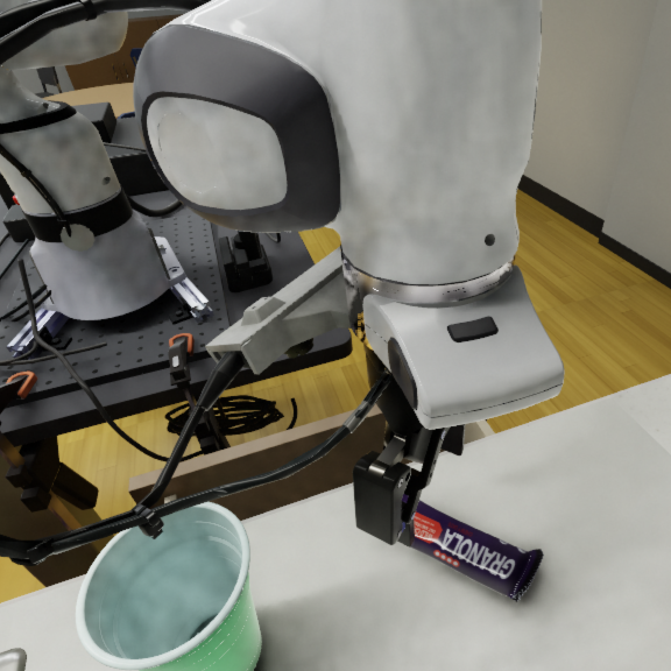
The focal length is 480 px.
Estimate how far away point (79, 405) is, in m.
0.558
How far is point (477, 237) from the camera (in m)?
0.202
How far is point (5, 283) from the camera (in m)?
0.787
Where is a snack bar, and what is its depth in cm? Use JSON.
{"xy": [489, 570], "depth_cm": 36.2}
